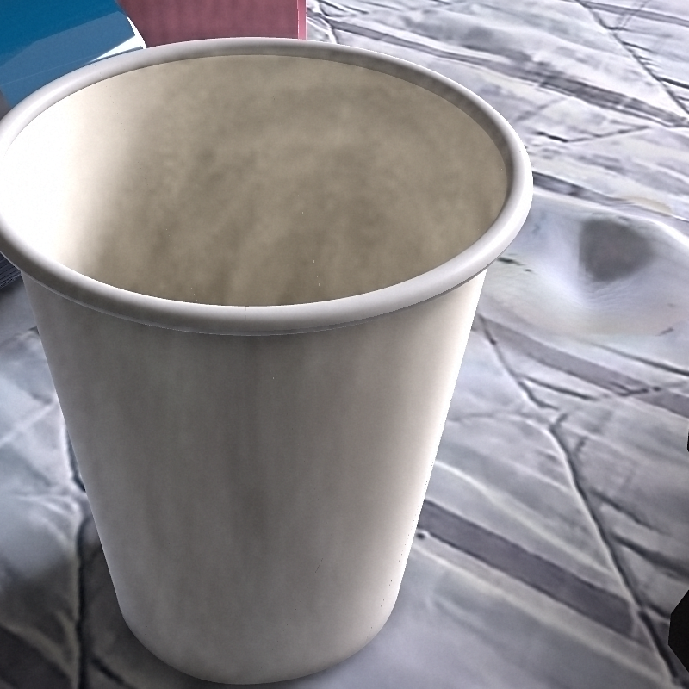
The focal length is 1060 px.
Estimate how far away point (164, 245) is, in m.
0.178
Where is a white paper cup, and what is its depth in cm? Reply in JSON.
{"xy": [251, 396], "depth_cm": 12.2}
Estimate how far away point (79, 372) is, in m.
0.132
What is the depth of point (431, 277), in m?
0.116
